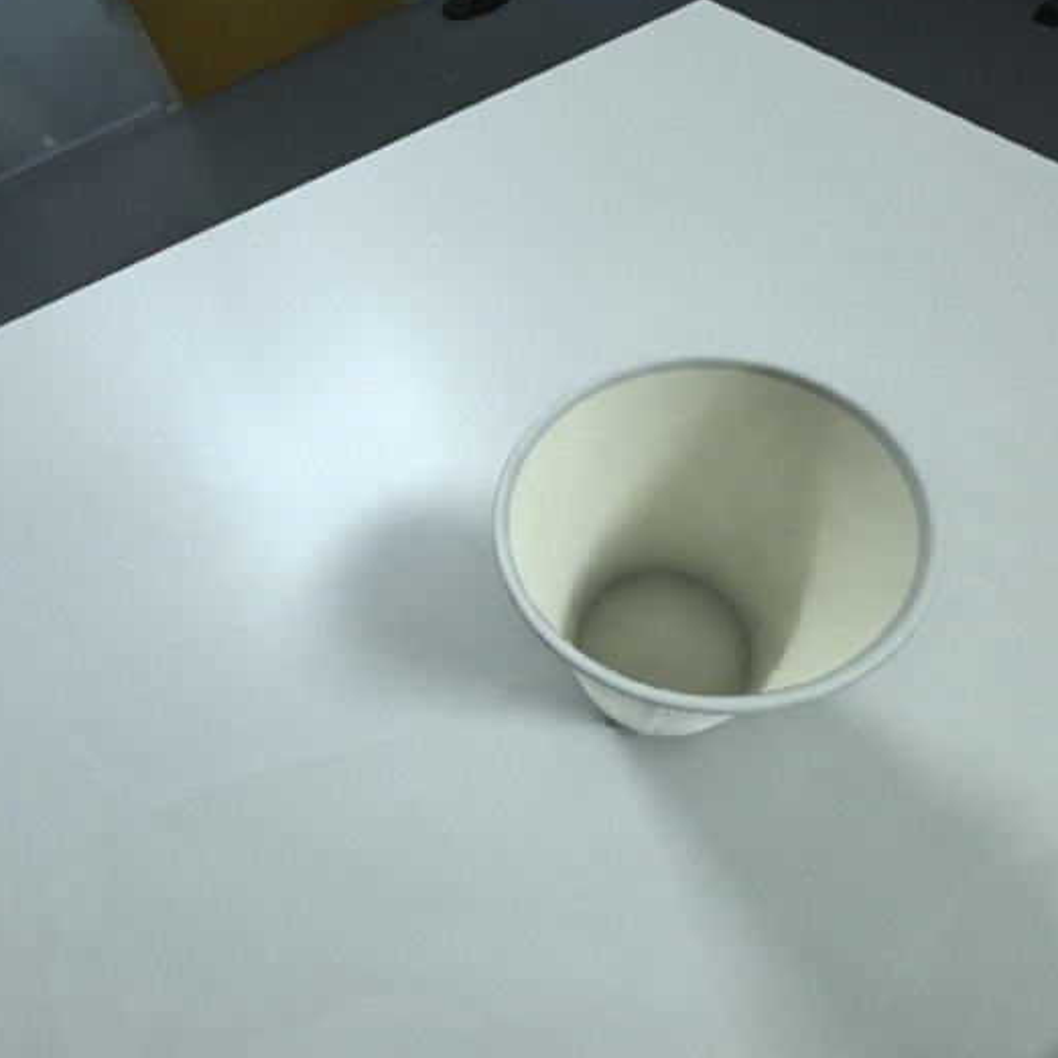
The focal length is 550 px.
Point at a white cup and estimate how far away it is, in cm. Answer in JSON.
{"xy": [663, 498], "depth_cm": 16.1}
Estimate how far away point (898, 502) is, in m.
0.104
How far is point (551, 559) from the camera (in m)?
0.151
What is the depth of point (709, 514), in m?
0.160
